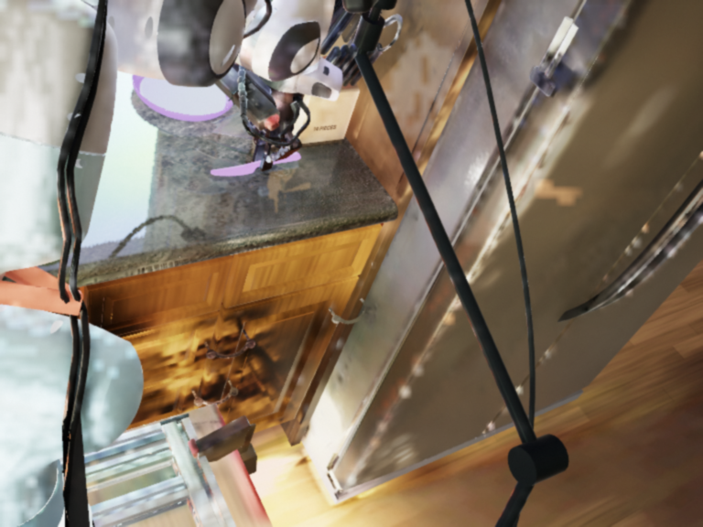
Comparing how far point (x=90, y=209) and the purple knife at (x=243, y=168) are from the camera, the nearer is point (x=90, y=209).
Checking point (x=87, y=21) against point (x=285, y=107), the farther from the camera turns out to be point (x=285, y=107).
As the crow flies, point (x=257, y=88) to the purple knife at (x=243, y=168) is 18.8 cm.
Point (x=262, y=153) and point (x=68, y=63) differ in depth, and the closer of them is point (x=68, y=63).
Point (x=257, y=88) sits 110.5 cm from the camera.
